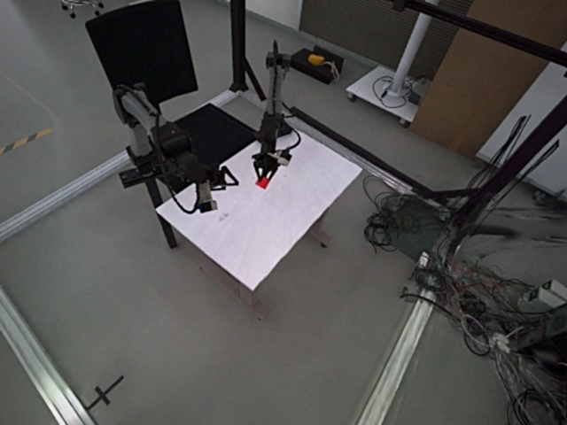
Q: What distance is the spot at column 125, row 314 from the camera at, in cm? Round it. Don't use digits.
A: One hundred fifty-two centimetres
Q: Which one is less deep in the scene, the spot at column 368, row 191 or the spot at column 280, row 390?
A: The spot at column 280, row 390
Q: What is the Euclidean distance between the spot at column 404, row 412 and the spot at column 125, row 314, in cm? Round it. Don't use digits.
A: One hundred thirty-nine centimetres
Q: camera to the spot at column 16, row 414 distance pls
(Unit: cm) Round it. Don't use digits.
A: One hundred twenty-four centimetres
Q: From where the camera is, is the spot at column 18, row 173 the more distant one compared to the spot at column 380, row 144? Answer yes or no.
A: No
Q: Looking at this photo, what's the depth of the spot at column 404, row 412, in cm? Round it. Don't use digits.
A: One hundred thirty-eight centimetres
